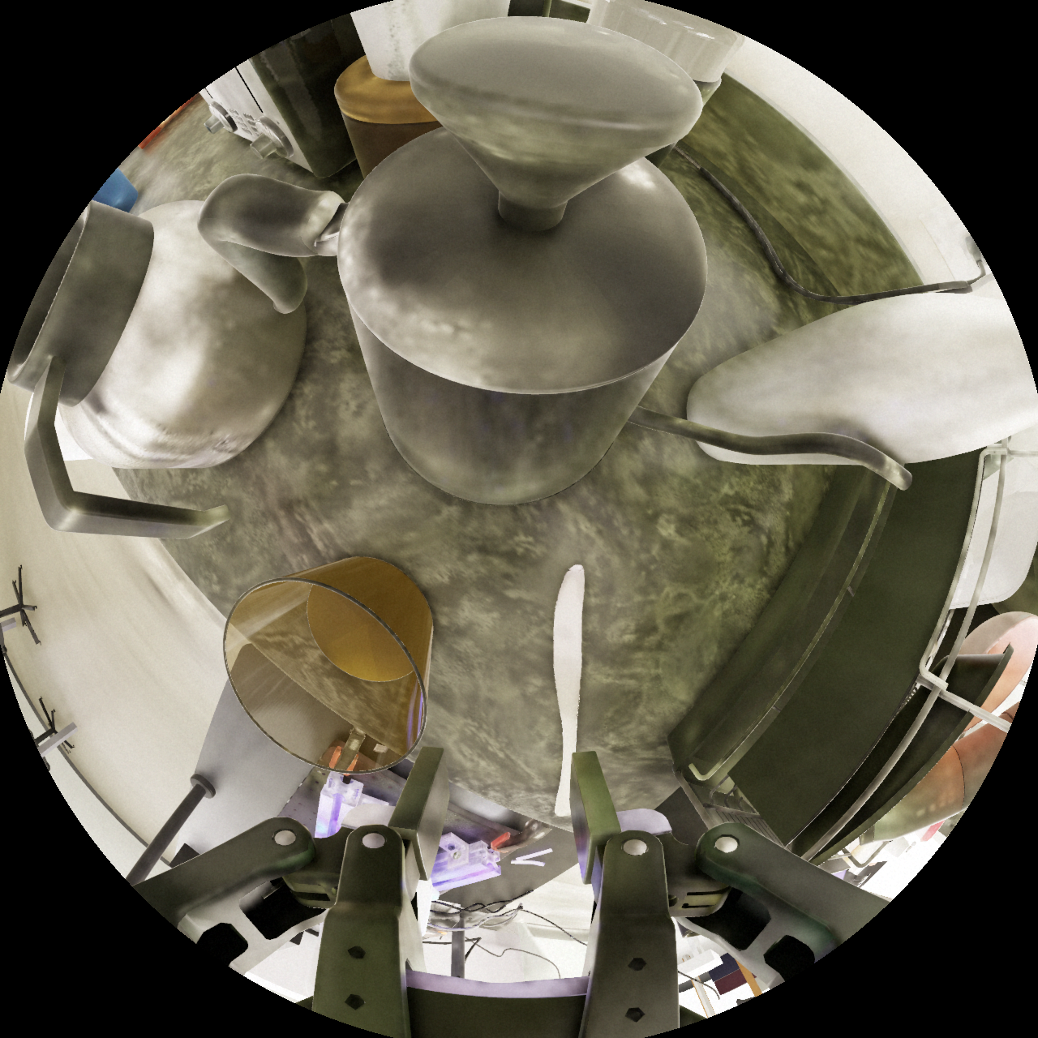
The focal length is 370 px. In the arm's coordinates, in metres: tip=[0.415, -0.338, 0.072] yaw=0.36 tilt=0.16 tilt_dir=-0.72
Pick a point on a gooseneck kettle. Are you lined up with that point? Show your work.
Gooseneck kettle: at (519, 451)
Where the gripper would land: (497, 618)
Error right in the picture ≈ 0.005 m
Error up in the picture ≈ 0.098 m
Picture right, in the arm's axes = (cos(yaw), sin(yaw)) = (cos(0.36), sin(0.36)) = (0.936, 0.352)
Picture up, in the arm's axes = (-sin(yaw), cos(yaw)) = (-0.352, 0.936)
Move = error right × picture right + error up × picture up = 0.005 × (0.936, 0.352) + 0.098 × (-0.352, 0.936) = (-0.030, 0.093) m
Target = tip + move = (0.415, -0.338) + (-0.030, 0.093) = (0.385, -0.245) m
Length of the move = √((-0.030)² + 0.093²) = 0.098 m
Lined up (within 0.02 m)? 0.098 ≥ 0.02, so no
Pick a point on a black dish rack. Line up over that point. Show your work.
Black dish rack: at (844, 676)
Where the gripper would land: (497, 618)
Error right in the picture ≈ 0.206 m
Error up in the picture ≈ -0.023 m
Picture right, in the arm's axes = (cos(yaw), sin(yaw)) = (cos(0.36), sin(0.36)) = (0.936, 0.352)
Picture up, in the arm's axes = (-sin(yaw), cos(yaw)) = (-0.352, 0.936)
Move = error right × picture right + error up × picture up = 0.206 × (0.936, 0.352) + (-0.023) × (-0.352, 0.936) = (0.201, 0.051) m
Target = tip + move = (0.415, -0.338) + (0.201, 0.051) = (0.616, -0.287) m
Length of the move = √(0.201² + 0.051²) = 0.207 m
Already lined up (within 0.02 m)? 0.207 ≥ 0.02, so no
